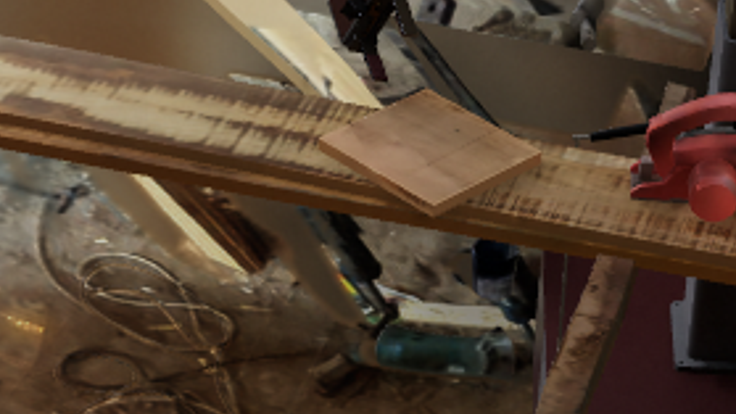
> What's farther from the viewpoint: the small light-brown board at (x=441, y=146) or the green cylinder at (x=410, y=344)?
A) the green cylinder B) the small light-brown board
A) the green cylinder
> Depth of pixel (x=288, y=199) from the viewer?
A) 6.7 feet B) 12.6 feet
B) 12.6 feet
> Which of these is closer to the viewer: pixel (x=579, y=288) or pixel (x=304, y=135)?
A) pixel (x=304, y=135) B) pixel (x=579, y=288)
A) pixel (x=304, y=135)
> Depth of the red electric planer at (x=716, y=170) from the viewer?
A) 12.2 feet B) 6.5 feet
A) 12.2 feet
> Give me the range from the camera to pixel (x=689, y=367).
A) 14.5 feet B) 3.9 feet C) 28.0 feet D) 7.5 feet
A) 14.5 feet
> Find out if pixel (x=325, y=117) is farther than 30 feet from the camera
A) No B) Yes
A) No
